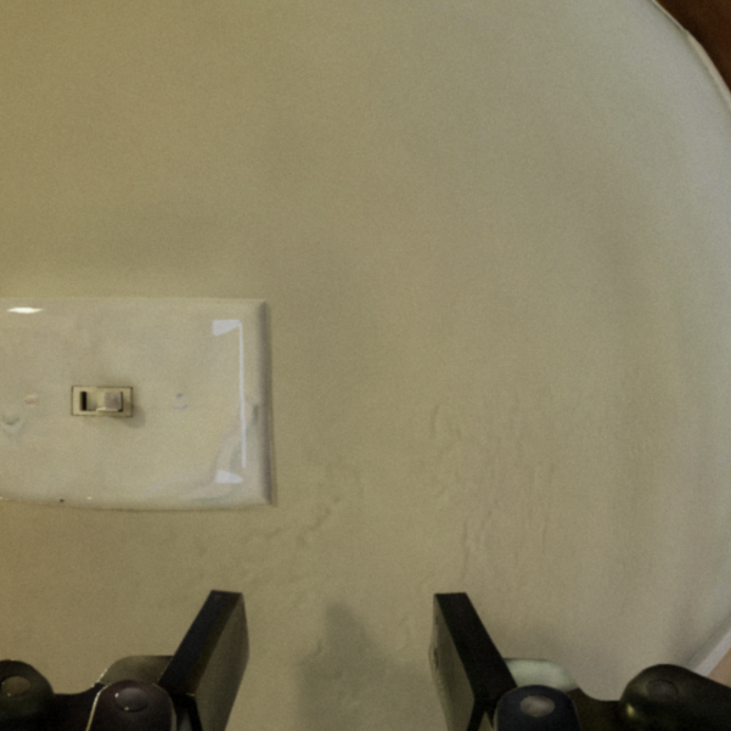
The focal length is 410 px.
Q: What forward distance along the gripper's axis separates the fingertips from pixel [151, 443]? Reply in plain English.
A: 5.0 centimetres forward.
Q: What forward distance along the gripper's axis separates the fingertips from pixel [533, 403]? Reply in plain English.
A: 10.8 centimetres forward.
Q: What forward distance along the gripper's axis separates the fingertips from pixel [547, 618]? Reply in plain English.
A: 9.8 centimetres forward.
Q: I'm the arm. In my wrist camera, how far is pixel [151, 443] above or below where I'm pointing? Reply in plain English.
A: You need 3.5 centimetres up.
